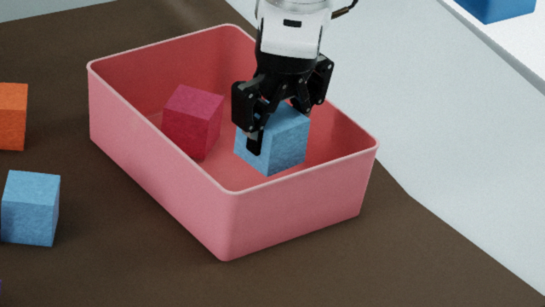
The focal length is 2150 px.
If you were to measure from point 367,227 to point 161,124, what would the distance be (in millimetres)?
320

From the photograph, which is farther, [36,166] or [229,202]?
[36,166]

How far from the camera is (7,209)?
252.0 centimetres

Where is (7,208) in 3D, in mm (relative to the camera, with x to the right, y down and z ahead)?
(-311, 64, 2519)

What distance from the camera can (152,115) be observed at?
9.188 feet

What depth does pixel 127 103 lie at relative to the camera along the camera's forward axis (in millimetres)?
2627

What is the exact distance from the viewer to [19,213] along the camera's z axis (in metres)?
2.523

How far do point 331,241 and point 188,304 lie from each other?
0.741ft

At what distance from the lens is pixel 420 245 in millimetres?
2639

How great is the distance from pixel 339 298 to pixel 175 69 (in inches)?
17.06

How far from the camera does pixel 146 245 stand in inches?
101.34

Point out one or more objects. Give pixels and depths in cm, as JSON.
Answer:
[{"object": "blue block", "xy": [35, 205], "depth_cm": 251.5}, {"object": "red block", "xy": [197, 131], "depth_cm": 270.5}]

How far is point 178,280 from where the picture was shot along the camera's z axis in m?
2.523

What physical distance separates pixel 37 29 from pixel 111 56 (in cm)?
27.2

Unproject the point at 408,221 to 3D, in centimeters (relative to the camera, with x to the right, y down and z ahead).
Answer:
(16.9, 8.4, 267.8)

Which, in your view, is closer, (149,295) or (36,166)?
(149,295)

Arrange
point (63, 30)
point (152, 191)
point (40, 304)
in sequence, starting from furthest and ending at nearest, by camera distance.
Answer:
1. point (63, 30)
2. point (152, 191)
3. point (40, 304)

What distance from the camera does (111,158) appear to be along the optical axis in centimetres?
271.3
